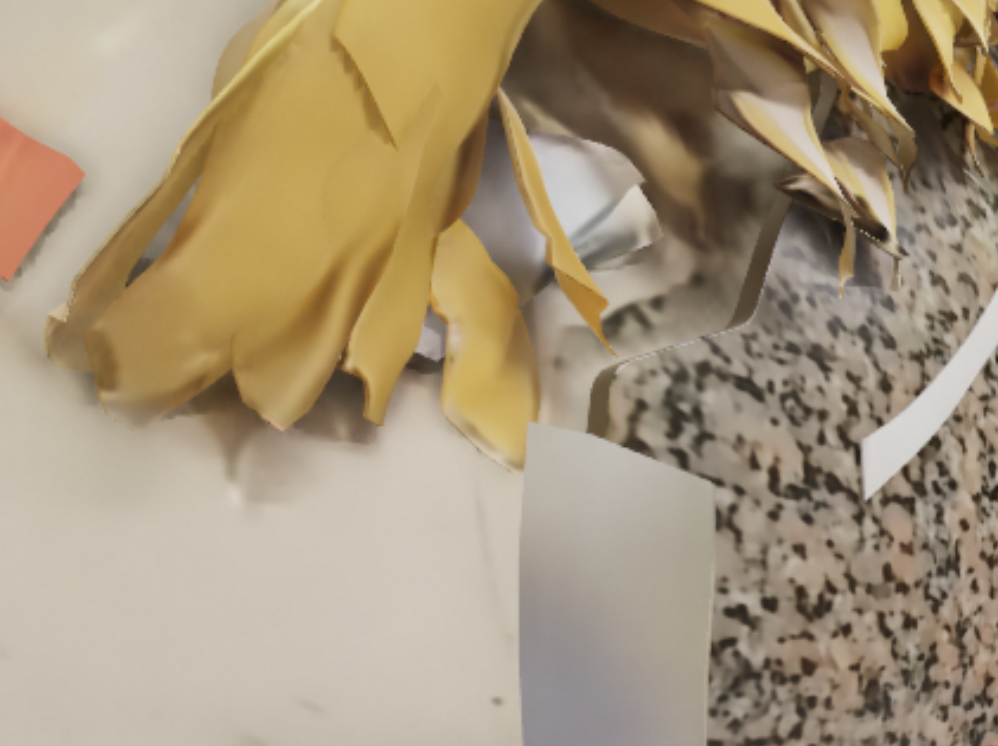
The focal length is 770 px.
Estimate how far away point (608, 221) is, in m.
0.214
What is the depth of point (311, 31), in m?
0.144
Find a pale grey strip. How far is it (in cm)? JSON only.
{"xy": [629, 600], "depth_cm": 11.0}
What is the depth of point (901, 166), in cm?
22.5
